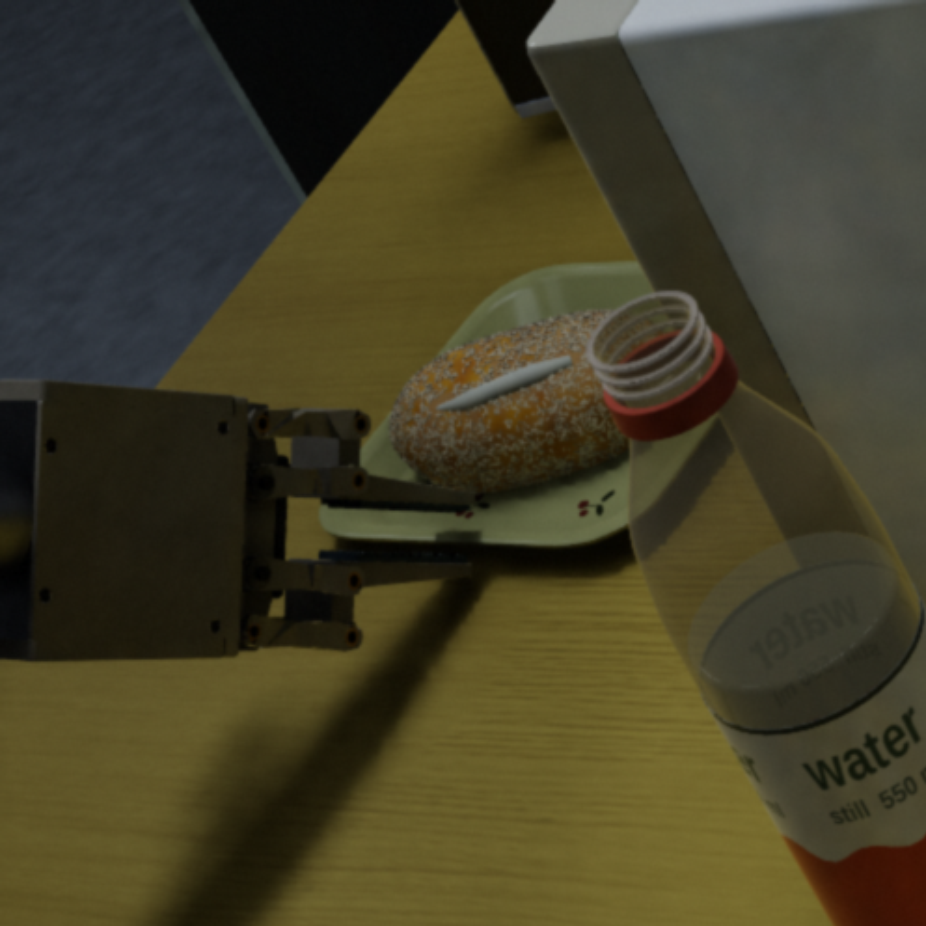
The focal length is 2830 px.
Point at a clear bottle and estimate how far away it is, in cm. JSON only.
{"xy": [880, 684], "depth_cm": 67.0}
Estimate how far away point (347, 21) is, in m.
2.404
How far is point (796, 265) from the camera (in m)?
0.709
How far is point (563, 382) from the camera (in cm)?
98.7
